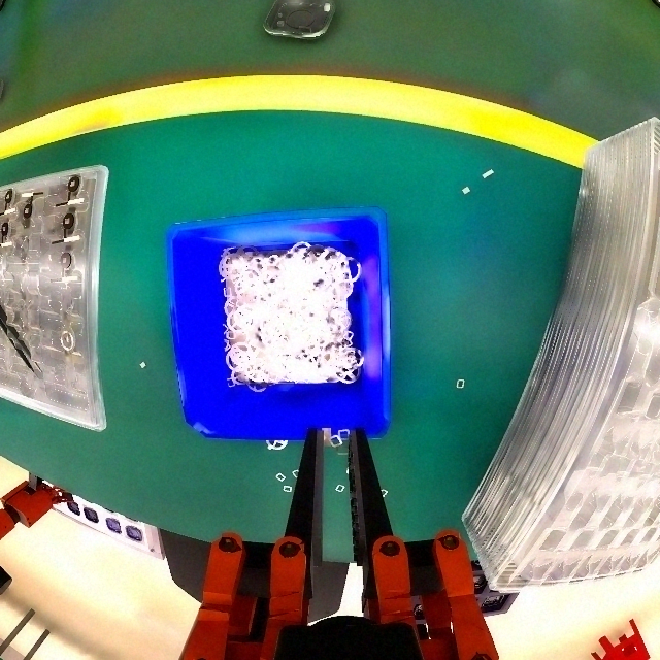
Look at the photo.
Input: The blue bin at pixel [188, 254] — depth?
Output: It's roughly 18.1 cm from the lens.
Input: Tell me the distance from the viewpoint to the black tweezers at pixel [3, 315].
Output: Roughly 23.2 cm from the viewpoint.
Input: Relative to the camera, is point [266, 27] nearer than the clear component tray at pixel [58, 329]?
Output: yes
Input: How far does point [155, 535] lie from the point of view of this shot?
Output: The camera is 72.5 cm from point [155, 535].
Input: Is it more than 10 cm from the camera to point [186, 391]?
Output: yes
